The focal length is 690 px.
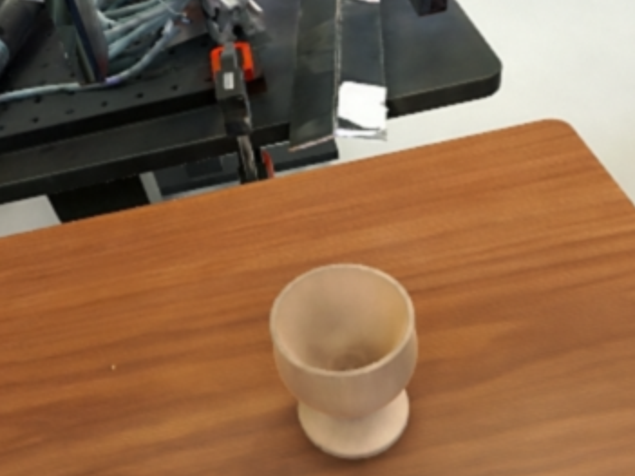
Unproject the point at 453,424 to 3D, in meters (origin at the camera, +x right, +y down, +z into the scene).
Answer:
(0.049, 0.068, 0.255)

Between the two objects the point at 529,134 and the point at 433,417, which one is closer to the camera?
the point at 433,417

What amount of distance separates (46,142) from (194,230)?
0.193 metres

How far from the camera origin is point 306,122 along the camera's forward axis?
0.442 meters

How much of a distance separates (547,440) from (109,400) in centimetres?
16.8

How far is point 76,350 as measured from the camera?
29.8 centimetres

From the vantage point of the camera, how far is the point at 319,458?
0.822 ft

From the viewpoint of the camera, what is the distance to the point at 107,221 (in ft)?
1.173

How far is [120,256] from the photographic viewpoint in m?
0.338

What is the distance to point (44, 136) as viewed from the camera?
18.52 inches

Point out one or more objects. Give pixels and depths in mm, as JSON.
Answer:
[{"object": "long dark angled strip", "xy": [350, 33], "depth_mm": 497}, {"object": "wooden cup", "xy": [350, 380], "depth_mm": 208}]

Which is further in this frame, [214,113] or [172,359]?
[214,113]

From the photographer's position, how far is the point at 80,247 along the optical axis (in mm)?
346

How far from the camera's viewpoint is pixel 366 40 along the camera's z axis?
494 millimetres

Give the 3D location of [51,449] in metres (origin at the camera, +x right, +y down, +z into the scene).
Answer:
(-0.105, 0.084, 0.263)

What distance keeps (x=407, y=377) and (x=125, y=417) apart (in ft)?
0.392

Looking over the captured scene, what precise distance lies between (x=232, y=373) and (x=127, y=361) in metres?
0.048

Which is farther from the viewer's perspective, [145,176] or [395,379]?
[145,176]
